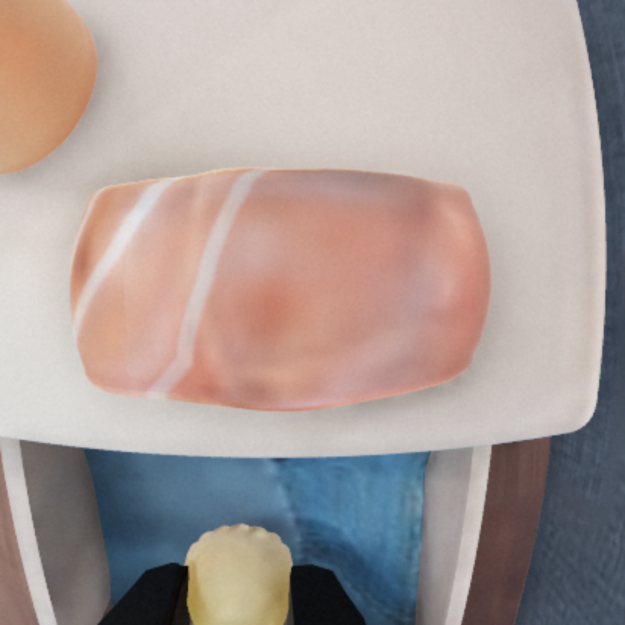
how much deeper in the frame is the pale yellow toy @ (240, 580) than the orange pink toy @ (401, 272)
Give it in inches. Answer in a sentence.
Along the optical axis, the pale yellow toy @ (240, 580) is offset behind the orange pink toy @ (401, 272) by 2.1 inches.
How far is the spot at pixel (28, 266) away from the pale yellow toy @ (240, 580)? Give it in inches. Answer in a sentence.
The actual distance between the spot at pixel (28, 266) and the pale yellow toy @ (240, 580) is close to 3.4 inches.
From where the camera is, is the spot at pixel (28, 266) the more distant one compared to the spot at pixel (322, 565)? Answer yes or no.
no
Assess if the spot at pixel (0, 367) is at a larger distance from the camera than the spot at pixel (240, 565). Answer yes or no.
no
Tell me how far into the scene the spot at pixel (52, 386) sits, measured from the camera. Give it in inches. Answer in a sentence.
The spot at pixel (52, 386) is at a depth of 3.0 inches.
Depth estimate for the spot at pixel (464, 94), please. Give it in inches. Answer in a sentence.
Seen from the camera, the spot at pixel (464, 94) lies at a depth of 3.2 inches.
How far is the spot at pixel (569, 390) from where the picture was taken? Give it in inches. Answer in a sentence.
The spot at pixel (569, 390) lies at roughly 3.5 inches from the camera.
